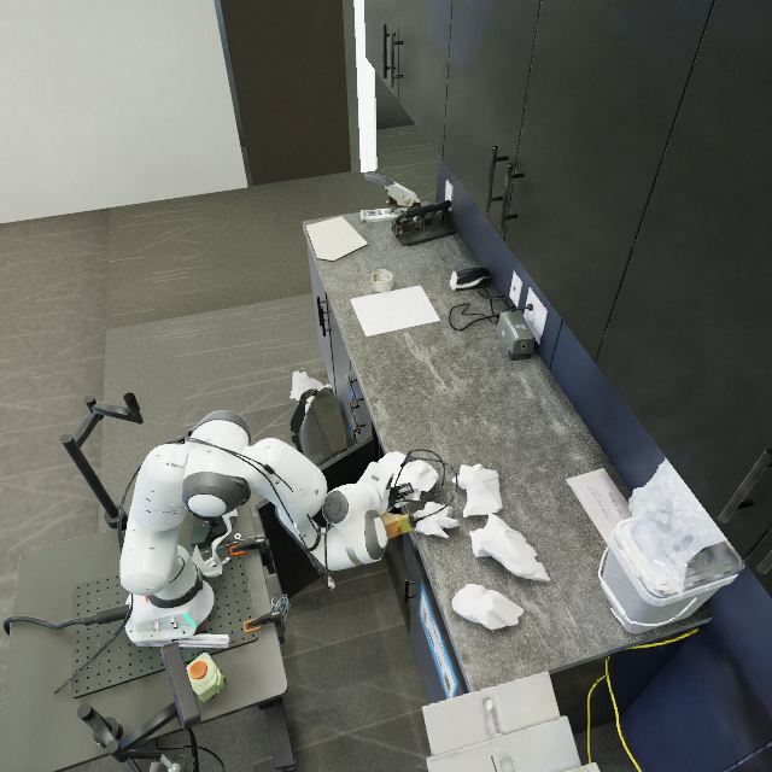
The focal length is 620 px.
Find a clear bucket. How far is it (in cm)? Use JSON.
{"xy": [630, 608], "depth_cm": 142.7}
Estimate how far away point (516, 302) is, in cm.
223.4
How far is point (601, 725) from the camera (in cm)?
212.9
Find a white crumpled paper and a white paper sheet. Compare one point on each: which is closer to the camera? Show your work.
White crumpled paper: at (504, 549), depth ≈ 156.2 cm
White paper sheet: at (378, 314), depth ≈ 230.9 cm
Compare the depths: 156.2 < 230.9
Closer to the camera: white crumpled paper
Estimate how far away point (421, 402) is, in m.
2.005
